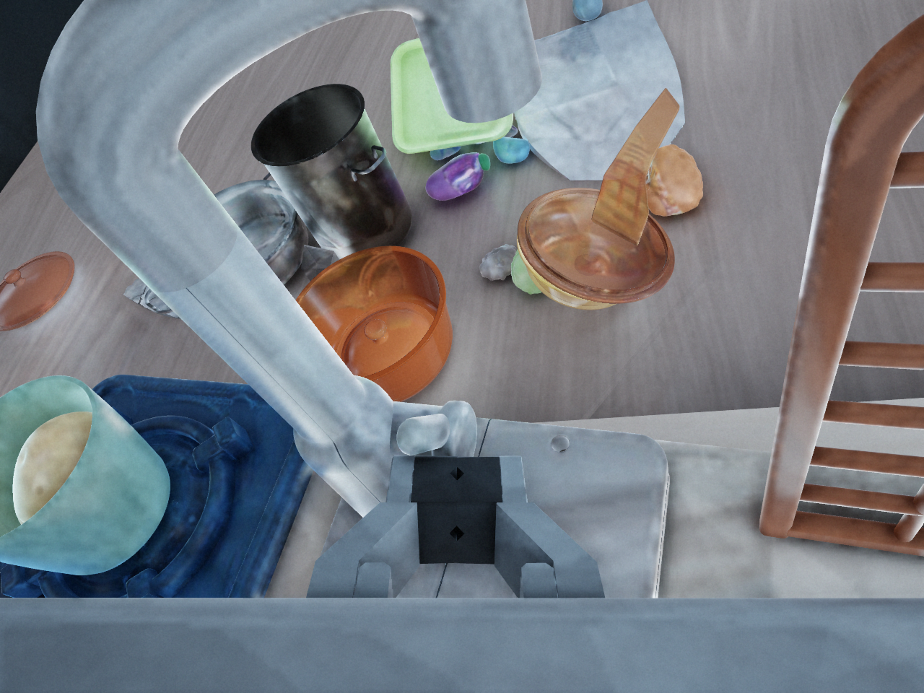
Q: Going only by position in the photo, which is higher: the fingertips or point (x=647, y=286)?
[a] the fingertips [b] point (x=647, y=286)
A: b
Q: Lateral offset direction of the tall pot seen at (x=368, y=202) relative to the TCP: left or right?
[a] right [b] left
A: b
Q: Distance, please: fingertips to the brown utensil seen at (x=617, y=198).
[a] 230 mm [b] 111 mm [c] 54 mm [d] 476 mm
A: a
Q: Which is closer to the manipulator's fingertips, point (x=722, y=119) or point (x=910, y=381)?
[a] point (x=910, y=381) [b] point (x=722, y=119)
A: a
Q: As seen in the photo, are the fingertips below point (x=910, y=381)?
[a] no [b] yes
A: b
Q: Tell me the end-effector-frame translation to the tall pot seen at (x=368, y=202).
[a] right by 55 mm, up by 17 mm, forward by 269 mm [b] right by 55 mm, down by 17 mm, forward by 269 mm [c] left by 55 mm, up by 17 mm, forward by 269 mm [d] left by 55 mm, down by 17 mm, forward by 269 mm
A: d
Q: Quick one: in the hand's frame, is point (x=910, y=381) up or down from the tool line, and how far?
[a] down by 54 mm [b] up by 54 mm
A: a
